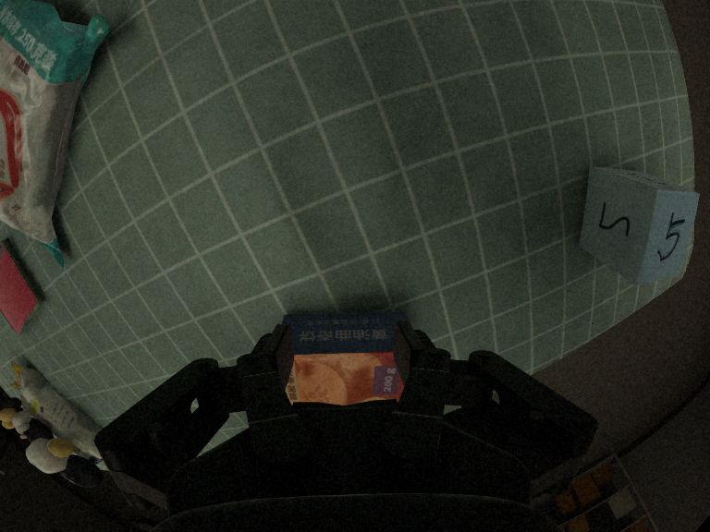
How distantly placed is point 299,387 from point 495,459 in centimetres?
16.3

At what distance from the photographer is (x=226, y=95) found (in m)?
0.161

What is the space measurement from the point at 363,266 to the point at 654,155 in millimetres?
295

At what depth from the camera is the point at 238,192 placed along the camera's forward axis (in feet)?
0.618

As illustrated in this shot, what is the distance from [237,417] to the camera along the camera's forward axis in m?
0.285

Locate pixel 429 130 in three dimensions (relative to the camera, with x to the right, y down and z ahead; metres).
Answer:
(0.046, -0.084, 0.177)

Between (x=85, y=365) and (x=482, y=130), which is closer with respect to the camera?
(x=482, y=130)

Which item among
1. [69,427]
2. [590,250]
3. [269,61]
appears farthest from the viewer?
[69,427]

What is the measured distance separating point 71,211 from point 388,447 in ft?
0.946

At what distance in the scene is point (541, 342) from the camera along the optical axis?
25.9 centimetres

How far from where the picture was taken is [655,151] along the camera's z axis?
6.99 inches

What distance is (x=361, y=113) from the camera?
171mm

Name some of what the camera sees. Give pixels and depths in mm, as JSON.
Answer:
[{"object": "light blue numbered cube", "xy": [623, 209], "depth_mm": 155}]

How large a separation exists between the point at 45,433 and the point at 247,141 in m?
0.494

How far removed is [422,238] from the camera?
20.8 cm

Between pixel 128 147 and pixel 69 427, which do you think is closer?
pixel 128 147

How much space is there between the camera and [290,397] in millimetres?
203

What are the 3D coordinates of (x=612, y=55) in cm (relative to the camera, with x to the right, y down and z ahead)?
(20.5, -16.7, 14.5)
